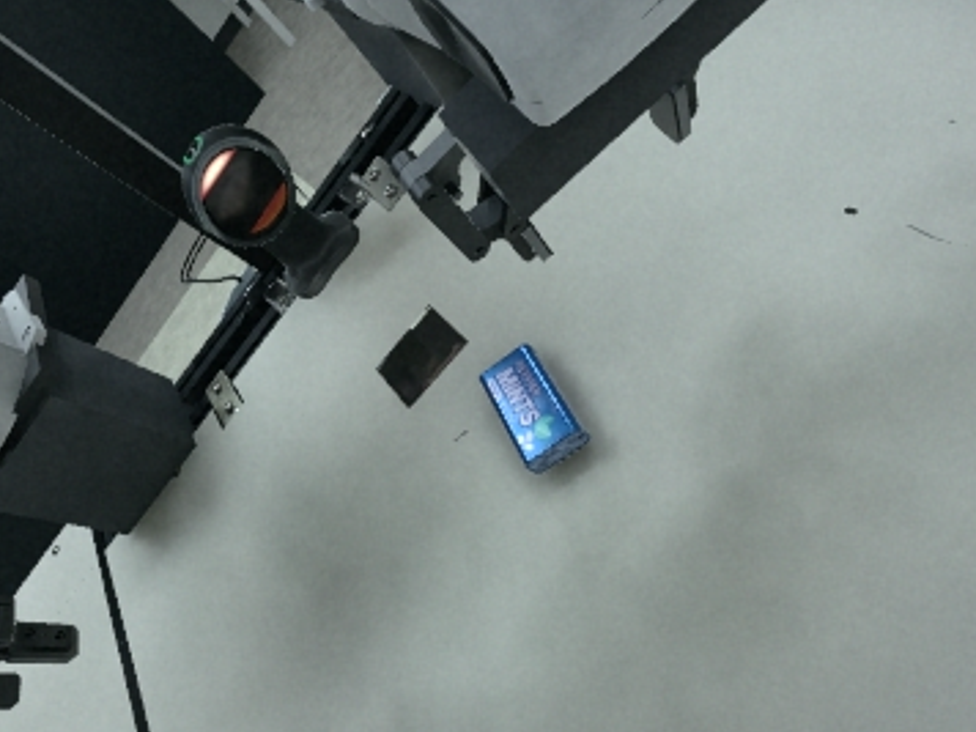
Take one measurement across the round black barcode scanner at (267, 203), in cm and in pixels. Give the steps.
Physical size ~ 8.0 cm
Opposite edges: (228, 243), (292, 179)
Apparent size = sqrt((292 - 228)**2 + (243 - 179)**2) = 91 px
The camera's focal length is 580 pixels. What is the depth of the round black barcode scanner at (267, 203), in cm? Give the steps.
Distance = focal length * physical size / apparent size = 580 * 8.0 / 91 = 51.0 cm
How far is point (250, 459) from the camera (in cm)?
56.7
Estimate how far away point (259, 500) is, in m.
0.540
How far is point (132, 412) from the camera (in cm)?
59.5
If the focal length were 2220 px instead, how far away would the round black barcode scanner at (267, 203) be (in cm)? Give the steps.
Distance = focal length * physical size / apparent size = 2220 * 8.0 / 91 = 195.2 cm
